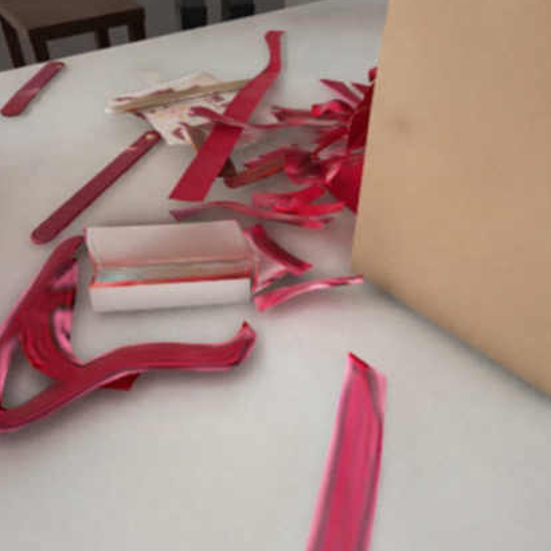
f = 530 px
### From the viewpoint of this shot, is the loose red ribbon at column 351, row 493 under 40 centimeters away? Write 1 for yes and 0 for no.
1

### From where the camera sits, does the dark red strap at column 114, row 168 lie nearer than the white folded card at column 157, row 250? Write 1 for yes and 0 for no.
0

### What's the depth of the red strip at column 192, row 178 in this frame, in centimetres? Round it.
roughly 31 centimeters

### Assess if the point at column 514, row 218 is at a larger distance from the camera than the point at column 176, row 231. Write 1 for yes and 0 for no.
0

### Can you estimate how far the point at column 514, row 85 is from the loose red ribbon at column 351, row 493, in centimetres? Round it.
roughly 17 centimeters

### The point at column 226, row 206 further away than the point at column 446, row 213? Write 1 for yes and 0 for no.
1

### For this image, determine the depth of the point at column 501, row 184. (in centimetres) Round it.
roughly 21 centimeters

